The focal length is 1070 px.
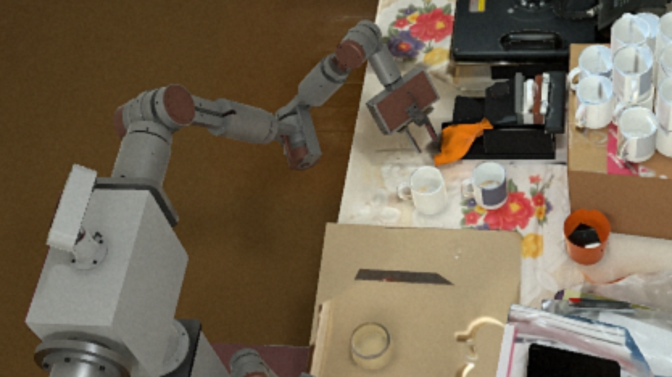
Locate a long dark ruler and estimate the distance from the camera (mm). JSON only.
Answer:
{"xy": [416, 276], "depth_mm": 2476}

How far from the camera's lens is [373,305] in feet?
8.07

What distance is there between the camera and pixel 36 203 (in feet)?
12.43

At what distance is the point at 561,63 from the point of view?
101.76 inches

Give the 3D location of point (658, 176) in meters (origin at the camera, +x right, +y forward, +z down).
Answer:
(0.678, 2.217, -0.025)

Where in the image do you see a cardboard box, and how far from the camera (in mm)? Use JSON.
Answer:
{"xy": [592, 173], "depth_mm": 2258}

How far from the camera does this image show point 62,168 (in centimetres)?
385.4

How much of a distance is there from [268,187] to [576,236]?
148.3 cm

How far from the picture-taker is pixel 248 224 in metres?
3.57

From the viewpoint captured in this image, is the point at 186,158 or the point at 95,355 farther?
the point at 186,158

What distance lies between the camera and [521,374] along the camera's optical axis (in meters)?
2.04

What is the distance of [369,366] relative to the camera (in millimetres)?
2361

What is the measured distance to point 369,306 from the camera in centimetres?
245.8

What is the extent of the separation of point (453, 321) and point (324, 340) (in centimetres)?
29.5

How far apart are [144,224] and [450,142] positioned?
0.90 meters

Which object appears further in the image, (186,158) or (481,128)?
(186,158)

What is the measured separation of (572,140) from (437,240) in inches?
16.45

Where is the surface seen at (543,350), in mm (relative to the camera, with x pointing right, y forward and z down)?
(400, 2050, 311)
